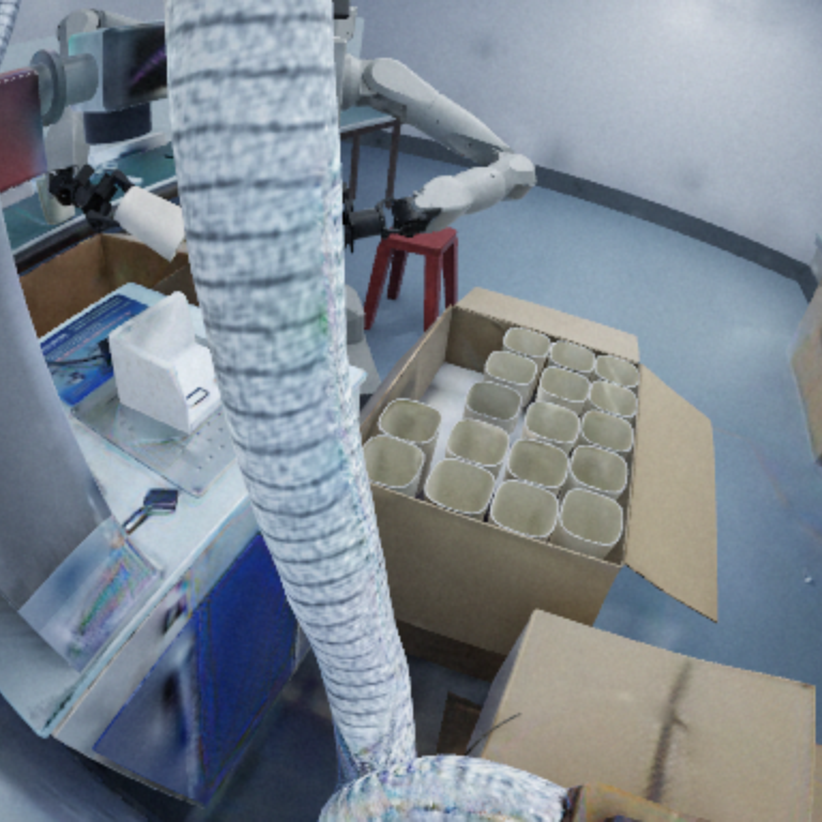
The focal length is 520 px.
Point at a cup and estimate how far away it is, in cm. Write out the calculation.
Pixel: (484, 439)
Edges: (449, 431), (504, 457)
Apparent size = √((504 - 449)² + (457 - 431)²) = 61 px
Real size ≈ 11.4 cm
Depth = focal length · real size / apparent size = 520 · 11.4 / 61 = 97.2 cm
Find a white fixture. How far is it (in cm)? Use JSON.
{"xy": [183, 367], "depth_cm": 75.8}
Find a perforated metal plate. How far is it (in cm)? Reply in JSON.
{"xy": [193, 452], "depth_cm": 65.5}
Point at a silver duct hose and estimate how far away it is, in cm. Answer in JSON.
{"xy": [251, 67], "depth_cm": 25.2}
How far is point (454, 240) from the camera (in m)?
2.236
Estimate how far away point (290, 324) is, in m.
0.352
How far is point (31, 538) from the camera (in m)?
0.357
